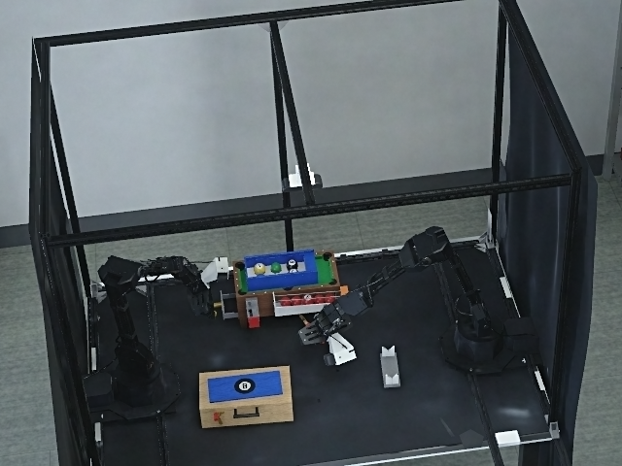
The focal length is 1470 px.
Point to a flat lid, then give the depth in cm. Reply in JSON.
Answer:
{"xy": [240, 382], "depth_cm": 388.8}

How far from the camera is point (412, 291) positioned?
13.888ft

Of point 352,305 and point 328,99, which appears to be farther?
point 328,99

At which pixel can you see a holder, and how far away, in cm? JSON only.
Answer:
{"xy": [393, 367], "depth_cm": 400.4}

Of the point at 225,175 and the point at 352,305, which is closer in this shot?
the point at 352,305

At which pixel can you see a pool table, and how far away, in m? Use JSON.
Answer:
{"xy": [236, 307], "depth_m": 4.142}

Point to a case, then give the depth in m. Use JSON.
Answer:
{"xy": [275, 407], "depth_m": 3.843}

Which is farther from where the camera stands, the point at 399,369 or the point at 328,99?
the point at 328,99

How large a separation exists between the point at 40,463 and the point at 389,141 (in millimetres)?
1763

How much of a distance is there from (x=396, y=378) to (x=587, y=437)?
1.08 meters

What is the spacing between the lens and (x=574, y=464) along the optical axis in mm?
4670

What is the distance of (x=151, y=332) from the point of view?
4.13m

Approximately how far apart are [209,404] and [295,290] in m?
0.43

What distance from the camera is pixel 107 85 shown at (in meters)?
5.17

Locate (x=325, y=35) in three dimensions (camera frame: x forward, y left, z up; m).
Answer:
(5.151, -0.050, 0.695)

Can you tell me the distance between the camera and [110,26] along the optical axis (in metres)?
5.01

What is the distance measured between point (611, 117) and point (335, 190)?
1.08 meters

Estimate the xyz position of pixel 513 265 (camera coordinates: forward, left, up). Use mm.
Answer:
(4176, -577, -93)

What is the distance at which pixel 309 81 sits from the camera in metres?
5.27

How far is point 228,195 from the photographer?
557.0cm

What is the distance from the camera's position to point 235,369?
403.5 cm
